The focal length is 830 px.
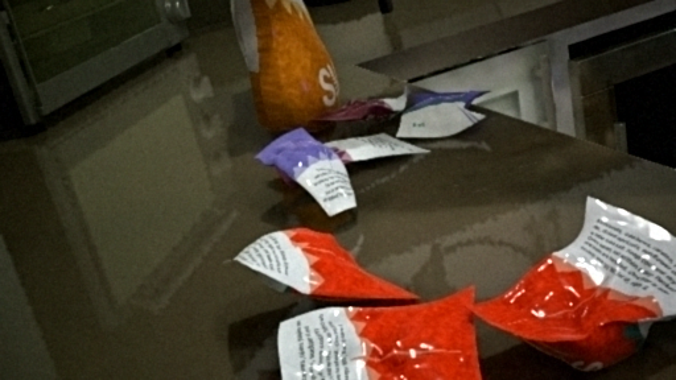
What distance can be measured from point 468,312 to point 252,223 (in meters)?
0.26

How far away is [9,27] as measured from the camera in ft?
3.37

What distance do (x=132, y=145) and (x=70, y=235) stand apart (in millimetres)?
238

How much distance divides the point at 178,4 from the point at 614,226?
111.1 cm

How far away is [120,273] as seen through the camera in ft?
1.85

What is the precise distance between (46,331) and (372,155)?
0.890ft

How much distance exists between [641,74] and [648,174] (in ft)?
2.36

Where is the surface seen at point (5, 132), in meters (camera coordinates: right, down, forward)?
(-0.442, -0.076, 1.098)

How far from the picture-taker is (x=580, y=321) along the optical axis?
1.141 ft

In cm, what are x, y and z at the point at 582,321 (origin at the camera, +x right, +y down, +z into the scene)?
(10.2, 5.5, 34.5)

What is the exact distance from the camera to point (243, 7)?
2.316 feet

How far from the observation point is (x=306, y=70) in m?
0.74

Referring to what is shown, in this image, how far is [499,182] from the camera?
1.854 feet

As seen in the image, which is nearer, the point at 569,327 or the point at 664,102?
the point at 569,327

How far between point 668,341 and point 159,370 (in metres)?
0.25

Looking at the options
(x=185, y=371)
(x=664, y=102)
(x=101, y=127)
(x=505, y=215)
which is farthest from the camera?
(x=664, y=102)

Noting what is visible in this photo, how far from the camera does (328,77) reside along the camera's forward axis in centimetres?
76.5

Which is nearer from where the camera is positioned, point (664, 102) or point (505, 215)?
point (505, 215)

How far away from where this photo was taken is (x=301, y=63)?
2.420 ft

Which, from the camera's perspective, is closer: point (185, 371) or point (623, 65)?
point (185, 371)

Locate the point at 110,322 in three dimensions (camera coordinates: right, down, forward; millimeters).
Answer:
(-137, 80, 498)

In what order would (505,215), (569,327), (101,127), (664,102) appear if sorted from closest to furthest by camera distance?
(569,327) → (505,215) → (101,127) → (664,102)

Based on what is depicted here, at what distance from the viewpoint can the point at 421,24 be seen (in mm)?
1155
